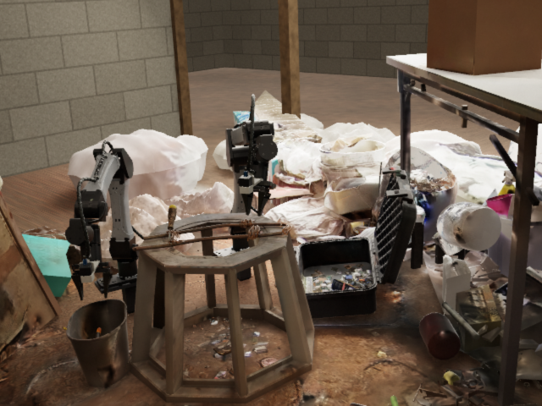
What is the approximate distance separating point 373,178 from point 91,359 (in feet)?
4.668

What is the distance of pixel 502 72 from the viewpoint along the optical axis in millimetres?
1789

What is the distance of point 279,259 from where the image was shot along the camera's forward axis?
5.572 ft

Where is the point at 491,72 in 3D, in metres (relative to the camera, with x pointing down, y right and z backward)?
(-0.356, 0.600, -1.776)

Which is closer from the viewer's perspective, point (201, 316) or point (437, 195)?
point (201, 316)

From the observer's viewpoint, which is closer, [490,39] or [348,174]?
[490,39]

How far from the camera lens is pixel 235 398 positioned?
5.355 feet

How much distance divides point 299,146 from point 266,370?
5.060ft

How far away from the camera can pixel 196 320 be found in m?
2.042

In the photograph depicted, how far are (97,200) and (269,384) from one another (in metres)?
0.680

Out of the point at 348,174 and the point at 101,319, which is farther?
the point at 348,174

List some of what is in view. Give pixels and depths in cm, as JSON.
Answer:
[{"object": "tapered stand", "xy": [171, 323], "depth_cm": 162.7}, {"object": "maroon can", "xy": [433, 324], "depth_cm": 179.4}, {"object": "grey-brown container", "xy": [103, 355], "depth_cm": 171.7}, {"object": "black parts case", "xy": [310, 254], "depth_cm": 232.7}]

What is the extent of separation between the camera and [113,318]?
1.907m

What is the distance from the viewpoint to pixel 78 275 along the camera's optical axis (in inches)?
69.06

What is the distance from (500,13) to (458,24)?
4.35 inches

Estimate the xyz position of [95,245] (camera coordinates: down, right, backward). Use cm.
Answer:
(11.8, -48.4, -177.1)

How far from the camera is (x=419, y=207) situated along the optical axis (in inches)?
90.58

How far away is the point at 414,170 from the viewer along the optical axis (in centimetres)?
253.9
